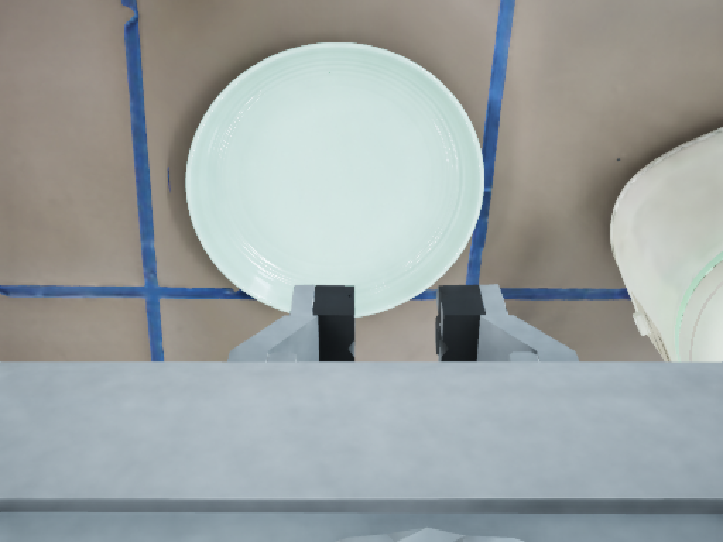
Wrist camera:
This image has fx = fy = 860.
1. Tell which is farther away: point <362, 439> or the pale green plate at <335, 146>.
(a) the pale green plate at <335, 146>
(b) point <362, 439>
(a)
2. If you measured straight from the pale green plate at <335, 146> to point <110, 7> with a ruler, what would you get?
(a) 45.2 cm
(b) 10.0 cm
(c) 16.5 cm
(d) 27.4 cm
(c)
3. I'm trying to figure out how much farther back point <199, 19> is than point <384, 501>. Any idea?
(a) 24.1 cm
(b) 41.5 cm
(c) 14.0 cm
(b)
4. I'd like the distance from the camera to point <294, 535>.
(a) 38.0 cm
(b) 21.6 cm
(c) 12.3 cm
(c)
5. How far does point <110, 7> lie from the point of view of this shot?
(a) 53.5 cm
(b) 255.3 cm
(c) 116.8 cm
(a)
6. Let me know the depth of point <69, 175>.
(a) 58.5 cm
(b) 31.7 cm
(a)
7. What is the true 3D distance from point <582, 222> to point <294, 535>?
(a) 19.3 cm
(b) 53.7 cm
(c) 32.2 cm
(d) 11.6 cm
(b)
